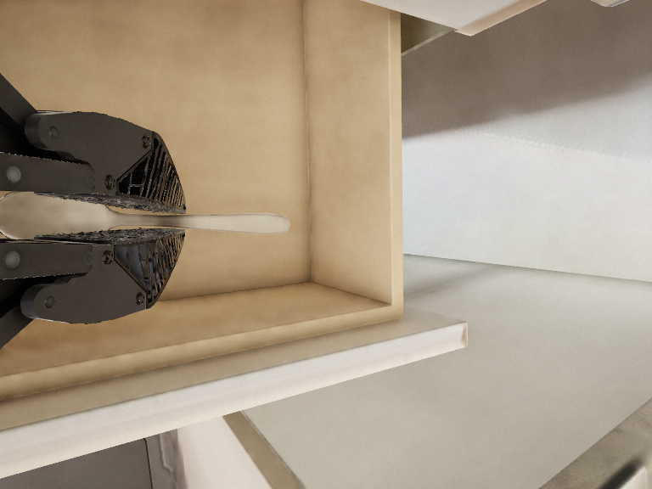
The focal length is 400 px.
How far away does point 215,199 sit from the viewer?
286mm

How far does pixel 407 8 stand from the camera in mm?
202

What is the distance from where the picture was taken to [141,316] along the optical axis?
233mm

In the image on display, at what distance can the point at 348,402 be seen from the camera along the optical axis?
310 millimetres

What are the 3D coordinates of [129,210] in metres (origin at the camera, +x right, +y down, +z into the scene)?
(-0.126, -0.022, 0.259)

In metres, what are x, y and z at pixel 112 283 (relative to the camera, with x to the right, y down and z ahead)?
(-0.067, 0.012, 0.126)

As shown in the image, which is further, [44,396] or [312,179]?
[312,179]

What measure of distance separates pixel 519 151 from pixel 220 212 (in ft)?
1.687

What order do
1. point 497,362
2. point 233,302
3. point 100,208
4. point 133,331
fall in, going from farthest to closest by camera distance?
1. point 497,362
2. point 233,302
3. point 133,331
4. point 100,208

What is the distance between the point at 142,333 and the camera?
19.9cm

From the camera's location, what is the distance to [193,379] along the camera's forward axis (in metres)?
0.165

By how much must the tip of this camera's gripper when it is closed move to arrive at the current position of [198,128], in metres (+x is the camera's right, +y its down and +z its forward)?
(-0.016, -0.068, 0.083)

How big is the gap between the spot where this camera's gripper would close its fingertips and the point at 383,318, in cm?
12.9

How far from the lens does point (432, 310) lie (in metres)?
0.498

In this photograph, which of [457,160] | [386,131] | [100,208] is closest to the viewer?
[100,208]

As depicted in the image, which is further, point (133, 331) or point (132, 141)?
point (133, 331)

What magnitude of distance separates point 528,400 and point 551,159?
41.9 cm

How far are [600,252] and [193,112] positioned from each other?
0.547 meters

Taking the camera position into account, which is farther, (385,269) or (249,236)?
(249,236)

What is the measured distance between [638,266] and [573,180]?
13.7cm

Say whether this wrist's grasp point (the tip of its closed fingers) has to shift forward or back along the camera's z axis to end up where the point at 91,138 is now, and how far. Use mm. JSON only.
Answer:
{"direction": "back", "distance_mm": 82}

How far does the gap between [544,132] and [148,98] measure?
542 millimetres

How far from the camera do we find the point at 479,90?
66.1 cm

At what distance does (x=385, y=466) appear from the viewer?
0.236 meters

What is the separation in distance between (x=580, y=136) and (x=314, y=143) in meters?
0.426

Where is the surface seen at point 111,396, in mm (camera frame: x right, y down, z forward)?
(-81, 57, 152)

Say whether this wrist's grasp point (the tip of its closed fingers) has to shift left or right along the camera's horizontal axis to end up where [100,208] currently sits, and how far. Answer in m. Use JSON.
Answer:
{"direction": "left", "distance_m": 0.028}
